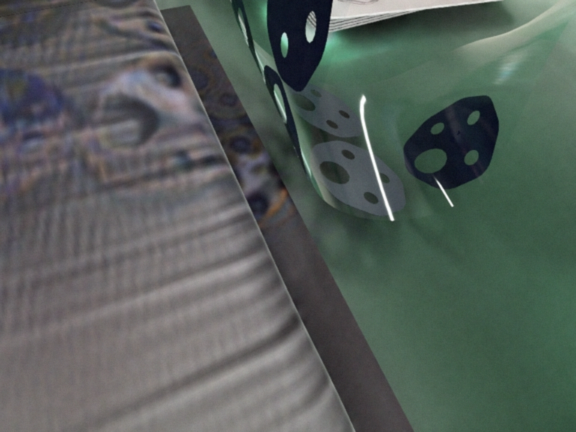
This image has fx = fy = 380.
<question>In three-dimensional space, how far apart are the clear film strip near (468, 98) and the spot at pixel (244, 11)? Answer in a sentence.</question>
<answer>The Euclidean distance from the clear film strip near (468, 98) to the spot at pixel (244, 11) measures 114 mm.</answer>
<question>Identify the one closer to the camera: the spot at pixel (351, 404) or the clear film strip near (468, 98). Answer in a sentence.</question>
<answer>Depth-wise, of the spot at pixel (351, 404) and the clear film strip near (468, 98), the nearer is the spot at pixel (351, 404).</answer>
<question>Need the farther of the spot at pixel (244, 11) and the spot at pixel (157, 156) from the camera. Answer in a sentence.</question>
<answer>Comparing the spot at pixel (157, 156) and the spot at pixel (244, 11), the more distant object is the spot at pixel (244, 11).</answer>
<question>please estimate depth for the spot at pixel (55, 269)
Tell me briefly.</question>
<answer>The depth of the spot at pixel (55, 269) is 90 mm.</answer>
